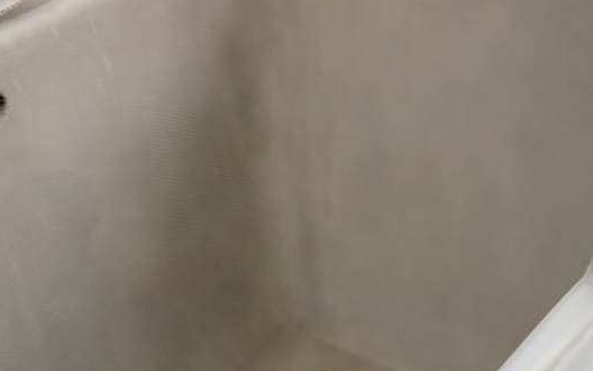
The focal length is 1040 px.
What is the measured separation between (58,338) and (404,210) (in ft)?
0.680

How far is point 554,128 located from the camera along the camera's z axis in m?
0.524

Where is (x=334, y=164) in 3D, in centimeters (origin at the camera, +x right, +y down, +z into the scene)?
(2.3, -1.2, 63.0)

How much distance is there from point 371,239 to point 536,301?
10.7cm

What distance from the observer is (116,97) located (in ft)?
1.744

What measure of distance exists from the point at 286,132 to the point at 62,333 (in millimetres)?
184

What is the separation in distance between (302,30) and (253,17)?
0.098 feet

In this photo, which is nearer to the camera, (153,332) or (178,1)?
(178,1)

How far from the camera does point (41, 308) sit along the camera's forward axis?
1.718 feet

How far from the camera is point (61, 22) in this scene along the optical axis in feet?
1.628

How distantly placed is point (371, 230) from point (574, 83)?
0.547ft

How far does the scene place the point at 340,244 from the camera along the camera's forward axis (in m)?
0.650

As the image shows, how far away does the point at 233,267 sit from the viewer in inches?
24.90

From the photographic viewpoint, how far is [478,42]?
21.00 inches

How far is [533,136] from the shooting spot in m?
0.533

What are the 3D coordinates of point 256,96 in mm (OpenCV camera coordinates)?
(-24, -52, 614)

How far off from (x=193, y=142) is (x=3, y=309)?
0.470 feet

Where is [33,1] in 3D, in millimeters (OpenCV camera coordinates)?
(-131, -91, 508)

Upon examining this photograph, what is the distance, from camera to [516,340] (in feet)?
1.925
